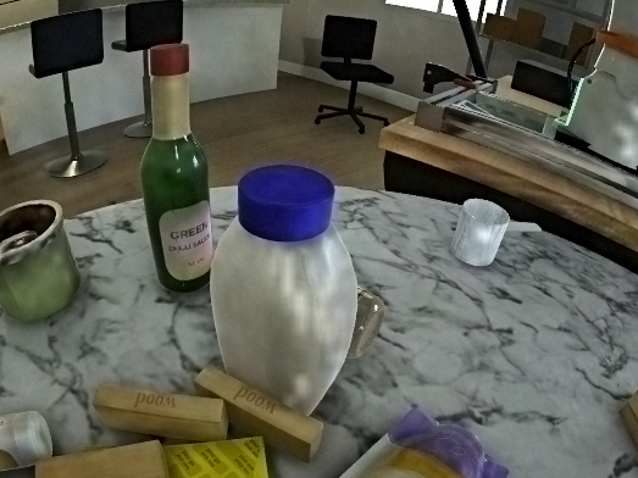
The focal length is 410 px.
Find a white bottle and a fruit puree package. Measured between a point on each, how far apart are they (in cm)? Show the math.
White bottle: pixel (287, 337), depth ≈ 17.4 cm
Fruit puree package: pixel (409, 476), depth ≈ 17.5 cm
Offset in the image plane ≈ 8.9 cm
Depth offset = 17.5 − 17.4 = 0.1 cm
Straight-line distance = √(offset in the image plane² + depth offset²) = √(8.9² + 0.1²) = 8.9 cm
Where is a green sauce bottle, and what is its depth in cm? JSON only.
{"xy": [177, 216], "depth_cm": 25.1}
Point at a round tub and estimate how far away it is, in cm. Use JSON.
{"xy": [40, 274], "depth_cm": 23.3}
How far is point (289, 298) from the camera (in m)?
0.16
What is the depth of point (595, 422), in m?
0.24
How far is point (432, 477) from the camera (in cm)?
17.5
